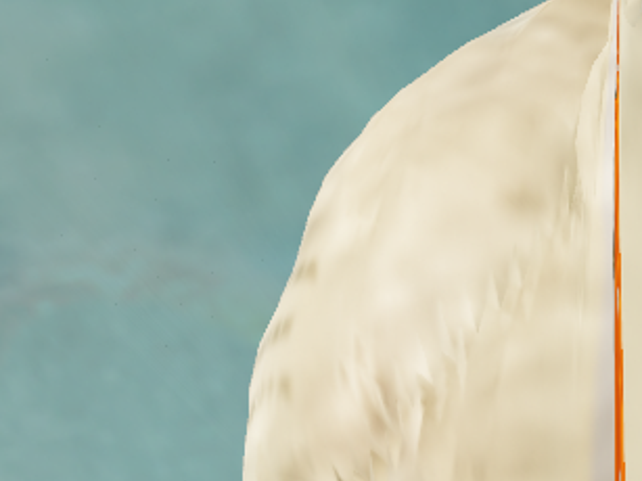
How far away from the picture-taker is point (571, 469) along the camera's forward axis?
0.127 metres

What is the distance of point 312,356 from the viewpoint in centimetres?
14.1

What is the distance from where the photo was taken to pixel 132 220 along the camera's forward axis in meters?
0.445

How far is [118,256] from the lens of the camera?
1.471 feet

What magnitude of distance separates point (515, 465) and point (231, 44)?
11.91 inches

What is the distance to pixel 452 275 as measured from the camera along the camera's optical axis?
0.138 m

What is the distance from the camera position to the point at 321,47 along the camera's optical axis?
419mm

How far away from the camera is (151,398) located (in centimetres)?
45.7

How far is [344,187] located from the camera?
14.9cm

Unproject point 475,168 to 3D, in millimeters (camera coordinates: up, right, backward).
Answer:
(4, 9, -143)

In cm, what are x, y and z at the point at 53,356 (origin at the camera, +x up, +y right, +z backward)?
(-2.2, -5.1, -46.2)

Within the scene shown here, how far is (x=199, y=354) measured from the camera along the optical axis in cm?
45.0

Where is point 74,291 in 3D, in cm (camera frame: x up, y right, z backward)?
(-1.0, -4.6, -45.5)
